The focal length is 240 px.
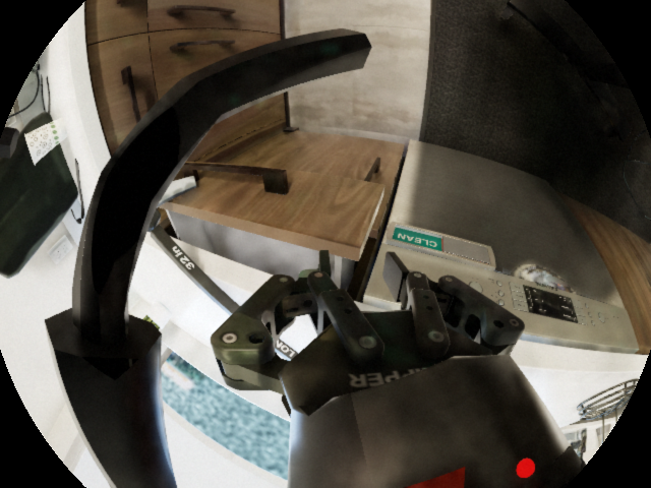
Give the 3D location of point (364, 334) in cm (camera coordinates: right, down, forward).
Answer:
(1.3, 3.1, 7.5)

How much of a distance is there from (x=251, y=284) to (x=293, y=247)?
16.6 cm

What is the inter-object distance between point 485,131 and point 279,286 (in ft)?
3.222

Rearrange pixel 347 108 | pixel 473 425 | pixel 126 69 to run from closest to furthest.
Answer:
pixel 473 425 < pixel 126 69 < pixel 347 108

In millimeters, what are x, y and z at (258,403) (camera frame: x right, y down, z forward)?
(-226, 539, 650)

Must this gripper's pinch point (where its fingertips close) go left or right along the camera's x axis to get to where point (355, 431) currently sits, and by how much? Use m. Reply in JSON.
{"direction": "left", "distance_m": 0.017}

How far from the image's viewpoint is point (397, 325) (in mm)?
89

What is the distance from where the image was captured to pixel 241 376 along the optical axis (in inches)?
2.96

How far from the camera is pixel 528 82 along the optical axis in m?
0.486

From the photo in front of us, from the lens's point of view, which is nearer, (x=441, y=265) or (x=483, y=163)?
(x=441, y=265)

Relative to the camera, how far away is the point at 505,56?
0.471 meters

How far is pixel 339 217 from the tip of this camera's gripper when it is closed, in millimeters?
108

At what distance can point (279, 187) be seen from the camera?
0.307 meters

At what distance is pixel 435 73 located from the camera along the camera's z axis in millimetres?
640

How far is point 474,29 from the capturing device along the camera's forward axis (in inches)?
18.11

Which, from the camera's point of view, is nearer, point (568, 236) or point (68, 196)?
point (568, 236)

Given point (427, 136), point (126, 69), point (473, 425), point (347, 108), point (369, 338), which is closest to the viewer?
point (473, 425)

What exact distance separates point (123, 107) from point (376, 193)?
53.5 cm

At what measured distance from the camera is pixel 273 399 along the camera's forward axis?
66.4 centimetres

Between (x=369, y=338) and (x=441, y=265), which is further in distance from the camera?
(x=441, y=265)

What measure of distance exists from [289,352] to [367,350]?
32.7cm

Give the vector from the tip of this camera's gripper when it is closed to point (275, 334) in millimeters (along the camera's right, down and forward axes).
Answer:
(-47, 30, -67)

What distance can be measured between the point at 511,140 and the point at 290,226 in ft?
3.123

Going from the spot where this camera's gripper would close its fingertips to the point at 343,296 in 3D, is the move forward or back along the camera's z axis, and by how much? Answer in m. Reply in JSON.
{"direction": "back", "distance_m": 0.076}

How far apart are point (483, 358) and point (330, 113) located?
1053 mm

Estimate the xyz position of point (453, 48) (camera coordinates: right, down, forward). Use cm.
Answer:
(45.7, -70.0, 54.6)

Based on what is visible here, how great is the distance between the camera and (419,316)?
0.085 meters
